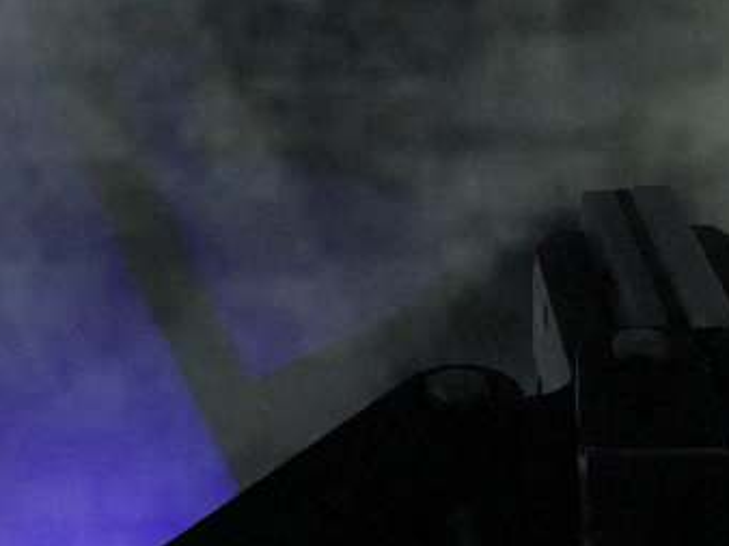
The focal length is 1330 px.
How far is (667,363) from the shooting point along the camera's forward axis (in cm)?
12.3

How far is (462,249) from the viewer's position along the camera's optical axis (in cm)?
17.4

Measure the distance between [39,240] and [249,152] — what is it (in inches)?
1.15

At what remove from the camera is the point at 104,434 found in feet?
0.557

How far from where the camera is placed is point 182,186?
0.568 feet

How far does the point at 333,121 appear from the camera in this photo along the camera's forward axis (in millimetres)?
175

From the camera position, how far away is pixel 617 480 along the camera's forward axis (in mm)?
99

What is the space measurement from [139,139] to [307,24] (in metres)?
0.027

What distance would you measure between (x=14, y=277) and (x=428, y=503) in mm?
82

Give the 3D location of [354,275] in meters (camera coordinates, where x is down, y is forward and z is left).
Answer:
(0.000, 0.173, 0.001)

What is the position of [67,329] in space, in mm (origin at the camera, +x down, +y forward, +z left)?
(7, 171, 38)

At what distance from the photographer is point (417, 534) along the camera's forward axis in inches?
4.31

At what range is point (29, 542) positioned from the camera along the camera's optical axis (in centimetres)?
16.8

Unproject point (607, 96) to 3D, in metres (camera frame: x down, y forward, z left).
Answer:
(-0.024, 0.177, -0.032)

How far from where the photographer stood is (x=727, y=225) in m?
0.176

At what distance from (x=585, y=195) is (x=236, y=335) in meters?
0.048

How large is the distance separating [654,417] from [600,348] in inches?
0.49
